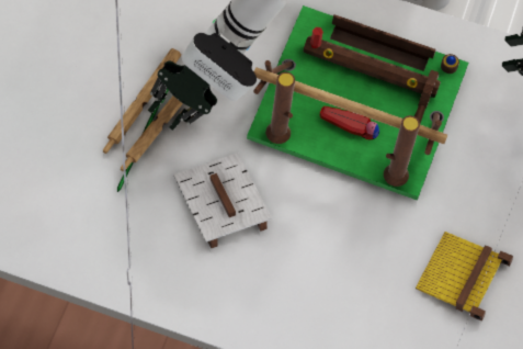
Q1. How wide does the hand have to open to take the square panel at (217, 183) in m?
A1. Roughly 0.1 m.

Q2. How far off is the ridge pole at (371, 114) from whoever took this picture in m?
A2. Roughly 2.4 m.

